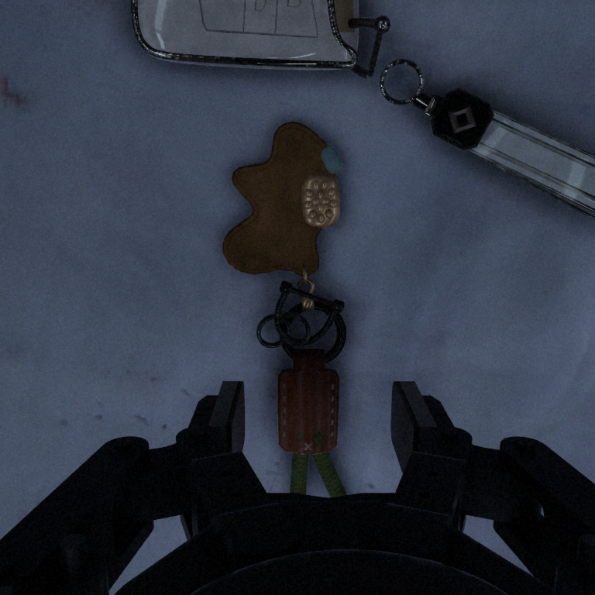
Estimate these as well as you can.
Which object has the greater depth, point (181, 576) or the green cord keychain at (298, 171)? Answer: green cord keychain at (298, 171)
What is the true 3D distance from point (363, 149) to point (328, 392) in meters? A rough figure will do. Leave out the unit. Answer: 0.09
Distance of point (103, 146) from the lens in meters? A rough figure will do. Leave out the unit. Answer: 0.22
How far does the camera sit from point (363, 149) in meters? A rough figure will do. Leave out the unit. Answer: 0.22
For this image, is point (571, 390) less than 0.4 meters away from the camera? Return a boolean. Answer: True
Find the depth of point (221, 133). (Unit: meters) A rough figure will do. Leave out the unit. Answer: 0.22
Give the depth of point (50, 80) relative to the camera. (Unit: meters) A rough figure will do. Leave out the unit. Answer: 0.21
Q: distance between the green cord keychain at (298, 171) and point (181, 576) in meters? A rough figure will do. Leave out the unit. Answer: 0.14
